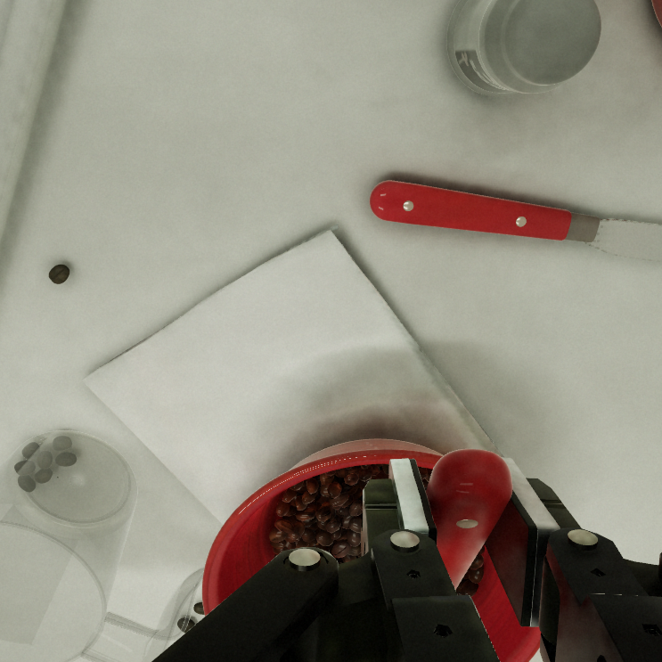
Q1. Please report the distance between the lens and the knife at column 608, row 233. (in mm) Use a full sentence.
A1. The range from the camera to the knife at column 608, row 233 is 293 mm.

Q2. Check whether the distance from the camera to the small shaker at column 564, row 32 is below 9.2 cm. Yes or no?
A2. no

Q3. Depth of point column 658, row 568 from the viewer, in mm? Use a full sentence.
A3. From where the picture was taken, point column 658, row 568 is about 118 mm away.

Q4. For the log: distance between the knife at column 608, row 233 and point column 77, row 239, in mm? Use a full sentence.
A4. The vector from the knife at column 608, row 233 to point column 77, row 239 has a length of 237 mm.

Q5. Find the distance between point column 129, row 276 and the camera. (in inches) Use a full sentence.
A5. The range from the camera to point column 129, row 276 is 12.0 in.

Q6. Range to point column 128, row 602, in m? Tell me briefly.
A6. Point column 128, row 602 sits 0.383 m from the camera.

